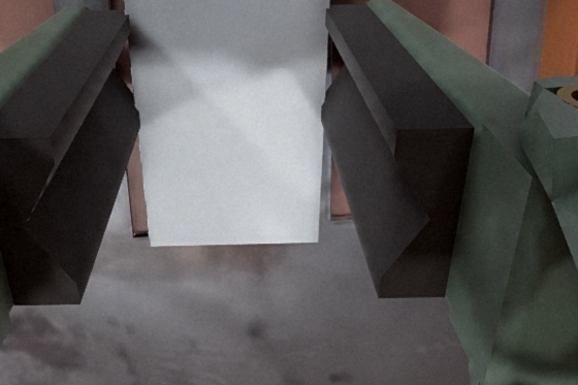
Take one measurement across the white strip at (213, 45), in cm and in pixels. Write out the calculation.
True size ~ 3.5 cm
Endpoints: (129, 47), (328, 44)
Apparent size = sqrt((328 - 129)**2 + (47 - 44)**2) = 199 px
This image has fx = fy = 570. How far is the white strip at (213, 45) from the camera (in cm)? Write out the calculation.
Distance = focal length * true size / apparent size = 570 * 3.5 / 199 = 10.0 cm
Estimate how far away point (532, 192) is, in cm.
4.5
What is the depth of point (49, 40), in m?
0.081
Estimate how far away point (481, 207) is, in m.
0.054
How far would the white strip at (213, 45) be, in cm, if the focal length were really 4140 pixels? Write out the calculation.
Distance = focal length * true size / apparent size = 4140 * 3.5 / 199 = 72.8 cm
